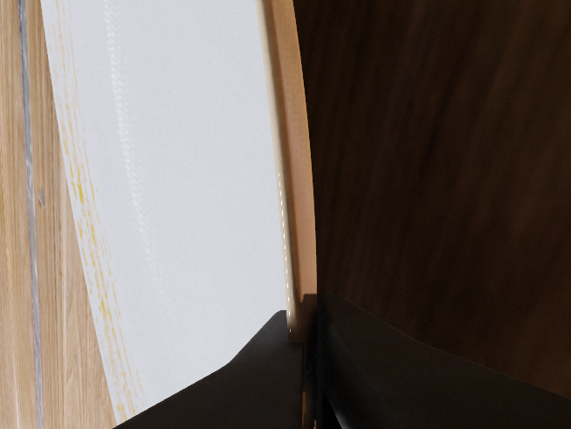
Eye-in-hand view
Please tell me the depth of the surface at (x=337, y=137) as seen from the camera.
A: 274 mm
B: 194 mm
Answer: B
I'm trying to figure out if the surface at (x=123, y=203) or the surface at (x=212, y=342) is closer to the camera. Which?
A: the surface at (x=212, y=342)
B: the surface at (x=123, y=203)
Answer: A
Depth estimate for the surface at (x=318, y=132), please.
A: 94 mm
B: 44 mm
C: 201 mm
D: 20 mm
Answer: C
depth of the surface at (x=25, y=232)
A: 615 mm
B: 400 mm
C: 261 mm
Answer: A
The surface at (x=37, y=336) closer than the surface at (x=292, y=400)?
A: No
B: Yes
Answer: A
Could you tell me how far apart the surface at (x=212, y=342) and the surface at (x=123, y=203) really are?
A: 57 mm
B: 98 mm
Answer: B
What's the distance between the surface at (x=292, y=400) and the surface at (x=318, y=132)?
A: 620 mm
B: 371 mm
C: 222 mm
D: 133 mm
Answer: D
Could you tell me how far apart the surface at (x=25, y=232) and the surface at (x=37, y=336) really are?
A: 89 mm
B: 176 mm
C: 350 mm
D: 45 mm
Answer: A
